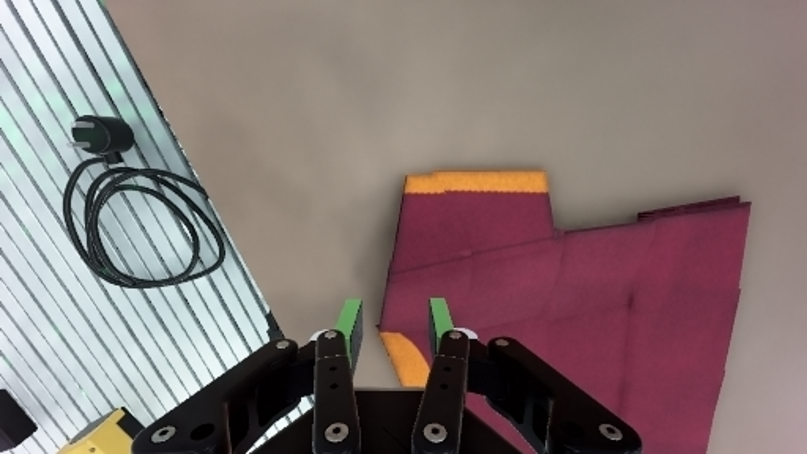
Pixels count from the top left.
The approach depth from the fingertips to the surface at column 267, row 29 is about 5.4 cm.
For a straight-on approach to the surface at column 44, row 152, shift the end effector 36.8 cm to the left and 9.7 cm up.
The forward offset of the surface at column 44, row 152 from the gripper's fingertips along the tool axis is 17.6 cm.
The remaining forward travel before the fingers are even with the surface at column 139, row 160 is 17.9 cm.
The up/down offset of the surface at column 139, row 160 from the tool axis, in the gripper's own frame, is 8.9 cm up.
